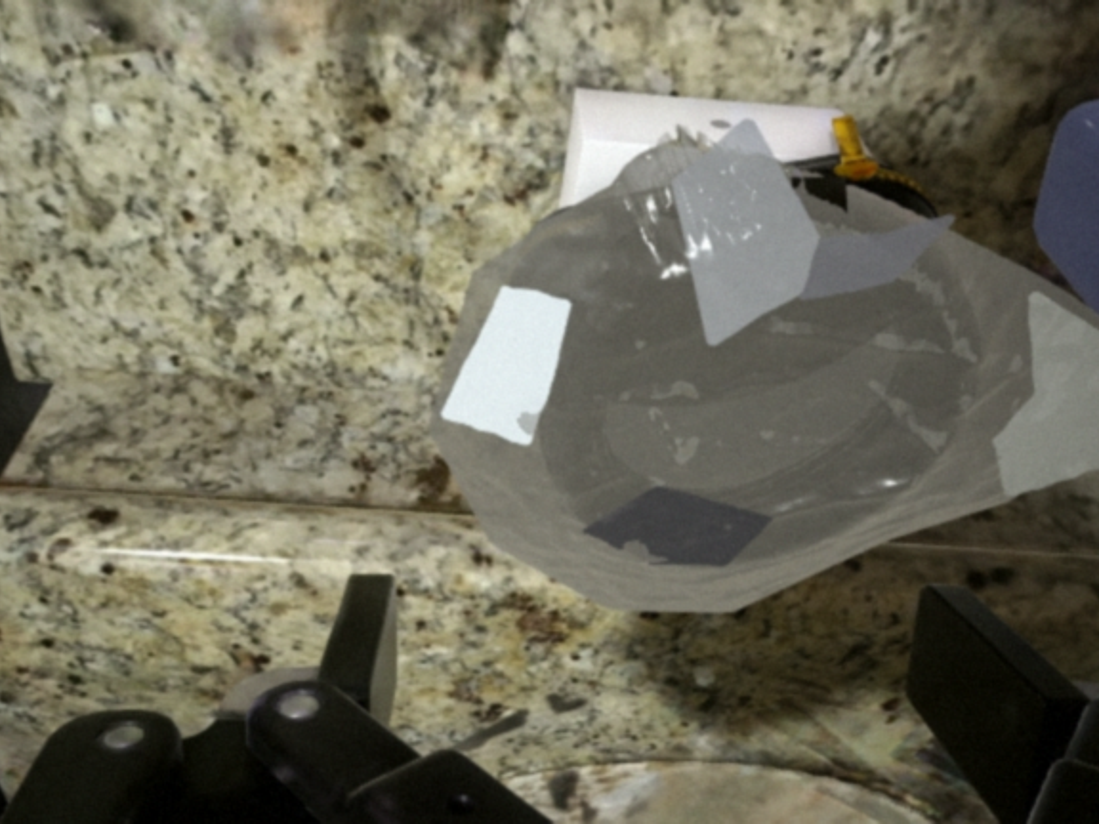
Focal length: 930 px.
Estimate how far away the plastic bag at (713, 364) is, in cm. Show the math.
True size ≈ 17.0 cm
Edges: (448, 465), (1000, 255)
Size in the image = √((1000 - 448)² + (465 - 255)²) = 591 px
Depth = focal length · true size / size in the image = 930 · 17.0 / 591 = 26.8 cm
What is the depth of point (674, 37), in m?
0.327
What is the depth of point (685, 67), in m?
0.334
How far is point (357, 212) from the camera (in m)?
0.371
